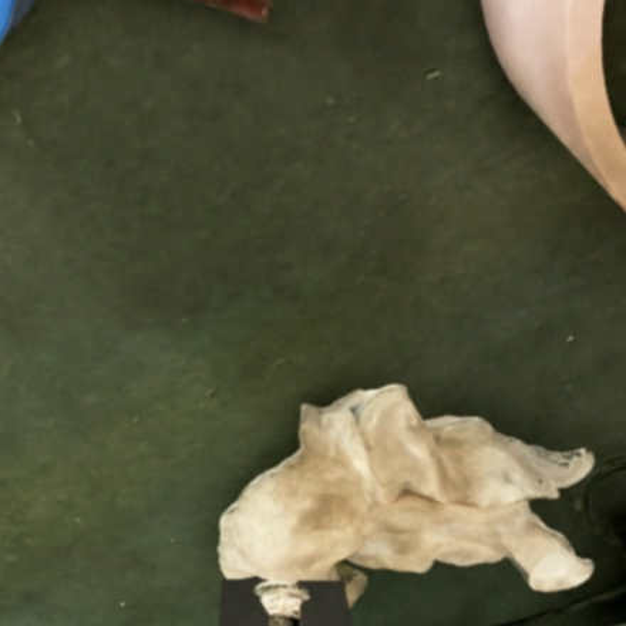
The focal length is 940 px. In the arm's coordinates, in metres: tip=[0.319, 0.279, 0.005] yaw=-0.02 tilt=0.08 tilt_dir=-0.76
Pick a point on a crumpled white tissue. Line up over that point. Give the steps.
Crumpled white tissue: pixel (386, 487)
Spot straight below the gripper: (248, 369)
Offset right in the image ~ 0.024 m
Offset up in the image ~ -0.003 m
Image right, in the arm's axes = (cos(yaw), sin(yaw)) = (cos(-0.02), sin(-0.02)) = (1.000, -0.020)
Image up, in the arm's axes = (-sin(yaw), cos(yaw)) = (0.020, 1.000)
Move = offset right * image right + offset up * image up = 0.024 * (1.000, -0.020) + (-0.003) * (0.020, 1.000) = (0.024, -0.003) m
New position = tip + move = (0.319, 0.279) + (0.024, -0.003) = (0.343, 0.276) m
Length of the move = sqrt(0.024**2 + (-0.003)**2) = 0.024 m
Already lined up (within 0.02 m)? 0.024 >= 0.02, so no
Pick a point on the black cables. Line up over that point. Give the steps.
Black cables: pixel (524, 623)
Spot straight below the gripper: (248, 369)
Offset right in the image ~ 0.077 m
Offset up in the image ~ -0.083 m
Image right, in the arm's axes = (cos(yaw), sin(yaw)) = (cos(-0.02), sin(-0.02)) = (1.000, -0.020)
Image up, in the arm's axes = (-sin(yaw), cos(yaw)) = (0.020, 1.000)
Move = offset right * image right + offset up * image up = 0.077 * (1.000, -0.020) + (-0.083) * (0.020, 1.000) = (0.075, -0.085) m
New position = tip + move = (0.319, 0.279) + (0.075, -0.085) = (0.394, 0.194) m
Length of the move = sqrt(0.075**2 + (-0.085)**2) = 0.113 m
Already lined up (within 0.02 m)? 0.113 >= 0.02, so no
